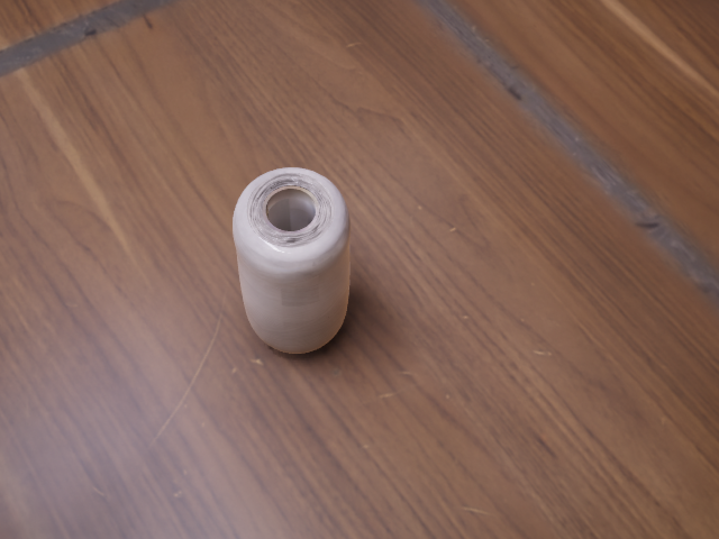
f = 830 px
Say whether the whitish cylinder at (275, 257) is located less than 0.73 m from the camera that shot this. Yes or no?
yes
What depth would a depth sensor at the camera report for point (58, 246), in metres?
0.442
Distance of point (484, 408) from the lens, in metres?
0.410
camera to point (97, 419) distance pls
Answer in metres.
0.399
Please determine how far apart point (252, 466) and the whitish cylinder at (275, 257) are. Answer in metres.
0.117
How far is point (336, 161) from where the picture was taken, in metres?
0.475
How far is point (484, 408) located from point (336, 161), in metres?
0.164
depth from camera for point (252, 466)
Answer in metres.
0.392
